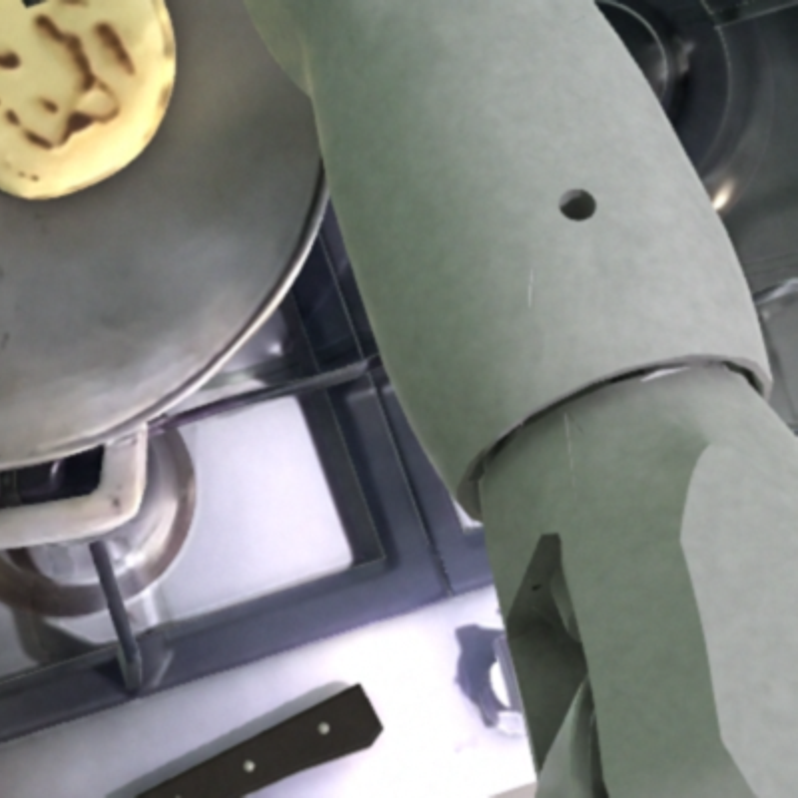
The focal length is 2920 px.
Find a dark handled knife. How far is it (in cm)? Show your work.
Position in the image: (344, 713)
Endpoints: (245, 738), (269, 785)
Apparent span = sqrt((269 - 245)**2 + (785 - 738)**2) = 53 px
Real span ~ 2.1 cm
Distance = focal length * real span / apparent span = 2920 * 2.1 / 53 = 115.7 cm
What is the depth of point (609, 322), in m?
0.80
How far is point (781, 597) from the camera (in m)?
0.74
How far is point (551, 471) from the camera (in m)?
0.79
